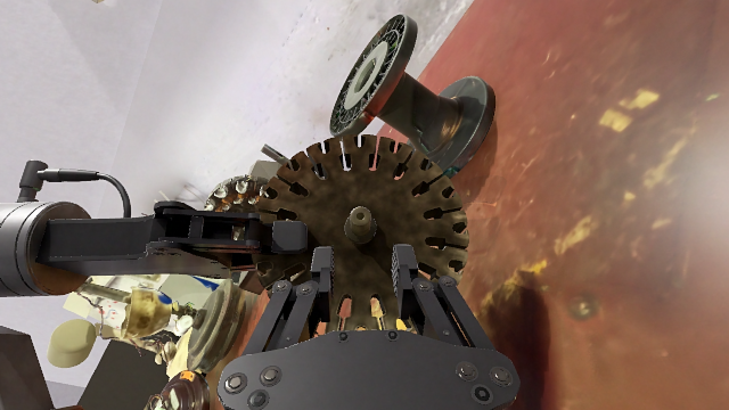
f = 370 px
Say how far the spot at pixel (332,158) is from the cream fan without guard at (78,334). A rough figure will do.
104 centimeters
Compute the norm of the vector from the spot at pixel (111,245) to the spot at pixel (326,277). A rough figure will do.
14 centimeters
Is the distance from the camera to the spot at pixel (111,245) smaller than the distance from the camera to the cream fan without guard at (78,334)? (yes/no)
yes
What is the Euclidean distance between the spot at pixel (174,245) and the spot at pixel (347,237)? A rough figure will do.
9 centimeters
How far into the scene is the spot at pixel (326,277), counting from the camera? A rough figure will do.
15 centimeters
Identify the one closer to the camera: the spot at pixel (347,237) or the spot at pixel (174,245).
the spot at pixel (174,245)
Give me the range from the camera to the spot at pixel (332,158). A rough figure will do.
24 centimeters
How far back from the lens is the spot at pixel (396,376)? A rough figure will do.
11 centimeters
